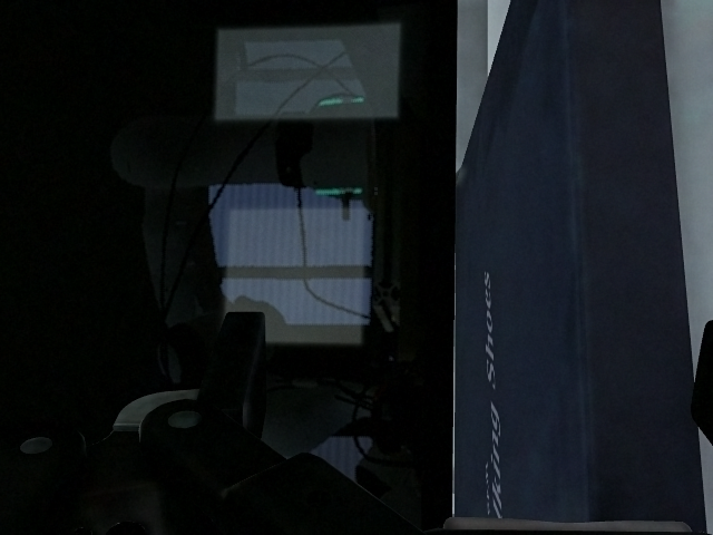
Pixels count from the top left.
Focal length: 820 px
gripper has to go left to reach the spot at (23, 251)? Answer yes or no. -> Yes
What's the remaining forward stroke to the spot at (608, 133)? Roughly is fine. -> 0.06 metres
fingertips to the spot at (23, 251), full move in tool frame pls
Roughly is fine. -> 0.24 metres to the left / 0.11 metres down / 0.35 metres forward
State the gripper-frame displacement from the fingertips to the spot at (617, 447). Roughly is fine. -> 0.04 metres to the right / 0.03 metres down / 0.01 metres forward
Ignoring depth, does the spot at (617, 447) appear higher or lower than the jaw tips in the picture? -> Lower
